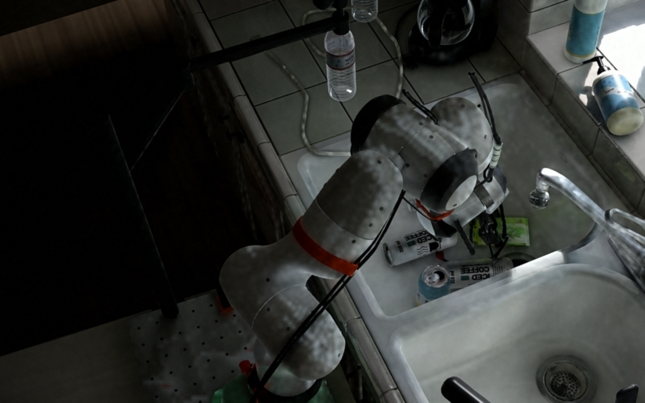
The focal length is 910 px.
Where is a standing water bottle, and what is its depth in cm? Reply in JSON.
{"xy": [338, 71], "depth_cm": 189.9}
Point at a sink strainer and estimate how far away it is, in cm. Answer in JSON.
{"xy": [566, 387], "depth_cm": 177.9}
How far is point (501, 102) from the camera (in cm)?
199.0
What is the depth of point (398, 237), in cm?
199.1
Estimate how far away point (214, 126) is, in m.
2.68
